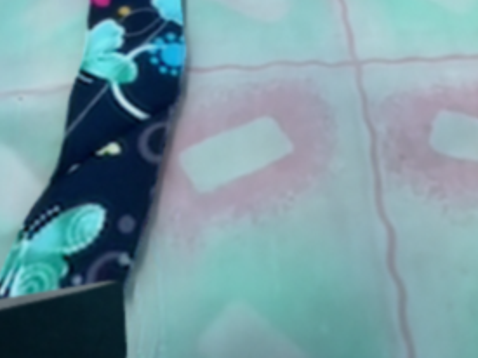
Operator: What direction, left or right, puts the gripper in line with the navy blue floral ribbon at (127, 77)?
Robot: Left.
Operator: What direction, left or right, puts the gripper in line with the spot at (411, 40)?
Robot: Right.
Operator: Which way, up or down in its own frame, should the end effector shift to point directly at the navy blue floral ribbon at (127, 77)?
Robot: Up.
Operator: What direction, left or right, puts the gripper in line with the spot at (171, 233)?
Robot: Left.
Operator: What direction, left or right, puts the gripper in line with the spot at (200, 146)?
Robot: Left.
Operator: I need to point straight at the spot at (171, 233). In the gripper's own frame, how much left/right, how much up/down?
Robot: Left 2.2 inches, then down 1.2 inches.
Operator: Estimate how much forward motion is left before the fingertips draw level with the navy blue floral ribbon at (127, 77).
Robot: About 6.0 inches.
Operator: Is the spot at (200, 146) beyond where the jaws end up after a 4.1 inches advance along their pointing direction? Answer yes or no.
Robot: Yes.
